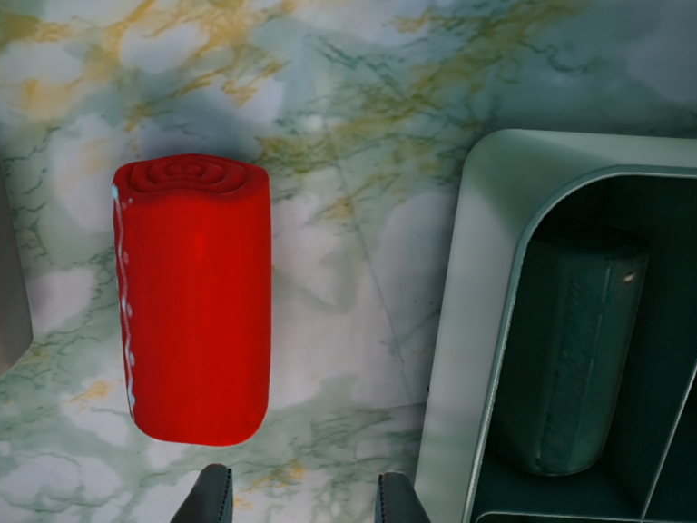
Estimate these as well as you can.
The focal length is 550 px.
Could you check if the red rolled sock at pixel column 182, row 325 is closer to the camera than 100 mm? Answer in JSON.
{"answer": false}

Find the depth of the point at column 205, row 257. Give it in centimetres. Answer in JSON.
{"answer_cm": 16.1}

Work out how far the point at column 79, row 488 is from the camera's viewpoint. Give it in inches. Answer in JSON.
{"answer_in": 10.1}

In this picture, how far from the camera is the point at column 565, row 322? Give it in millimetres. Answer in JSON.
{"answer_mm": 169}

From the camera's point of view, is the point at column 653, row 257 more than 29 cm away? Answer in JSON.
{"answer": false}

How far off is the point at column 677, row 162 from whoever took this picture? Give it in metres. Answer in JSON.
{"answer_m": 0.132}

